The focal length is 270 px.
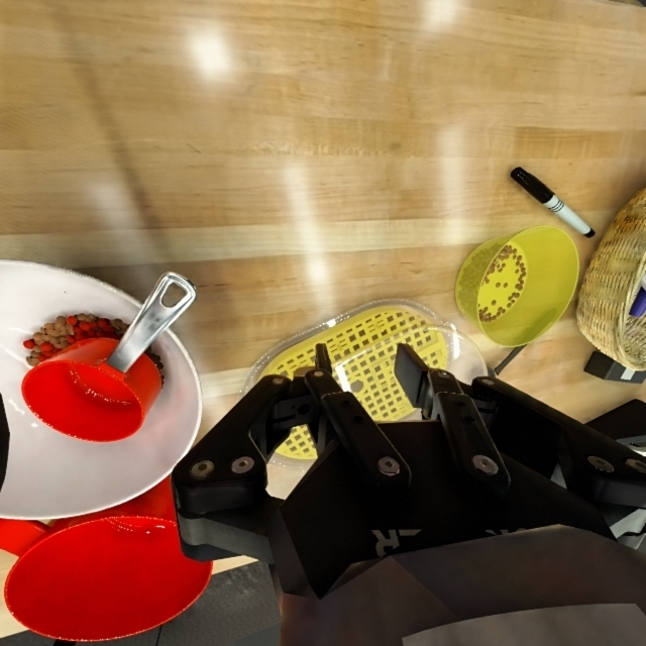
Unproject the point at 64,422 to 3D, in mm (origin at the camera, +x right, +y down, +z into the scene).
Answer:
(-186, 71, 193)

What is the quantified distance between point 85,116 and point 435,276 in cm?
31.1

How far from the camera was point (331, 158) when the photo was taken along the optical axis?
22.6cm

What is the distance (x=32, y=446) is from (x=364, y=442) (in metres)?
0.265

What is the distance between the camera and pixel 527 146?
0.871 feet

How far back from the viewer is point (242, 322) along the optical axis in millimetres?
250

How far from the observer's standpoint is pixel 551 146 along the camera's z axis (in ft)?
0.892

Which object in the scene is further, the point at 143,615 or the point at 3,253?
the point at 143,615

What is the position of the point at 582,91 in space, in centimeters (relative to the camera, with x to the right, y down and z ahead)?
(25.3, -22.6, 26.2)

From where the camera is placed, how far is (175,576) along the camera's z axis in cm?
25.9

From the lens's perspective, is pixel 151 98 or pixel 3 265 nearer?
pixel 3 265

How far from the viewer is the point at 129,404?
0.222 meters

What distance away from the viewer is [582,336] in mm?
373

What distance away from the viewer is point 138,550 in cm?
27.5

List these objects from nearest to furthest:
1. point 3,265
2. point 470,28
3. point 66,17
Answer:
point 3,265
point 66,17
point 470,28

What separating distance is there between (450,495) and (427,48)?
0.309 metres

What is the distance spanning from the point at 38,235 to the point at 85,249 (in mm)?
28
